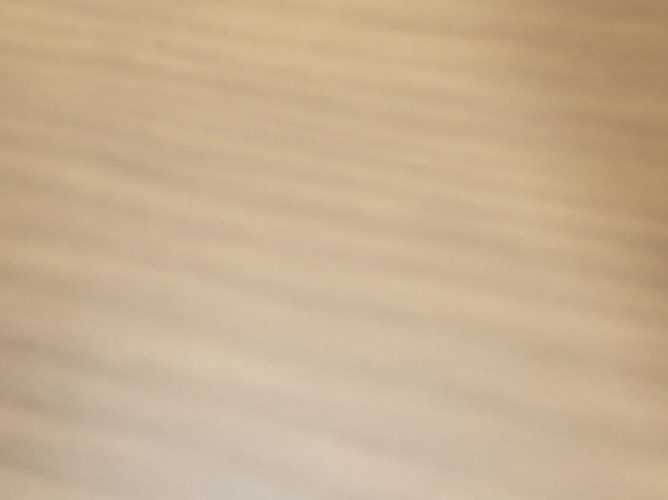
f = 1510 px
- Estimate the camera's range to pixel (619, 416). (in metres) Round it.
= 0.18
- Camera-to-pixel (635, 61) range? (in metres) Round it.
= 0.18
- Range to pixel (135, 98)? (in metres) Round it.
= 0.20
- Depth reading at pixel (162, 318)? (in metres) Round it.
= 0.20
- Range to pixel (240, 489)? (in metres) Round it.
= 0.19
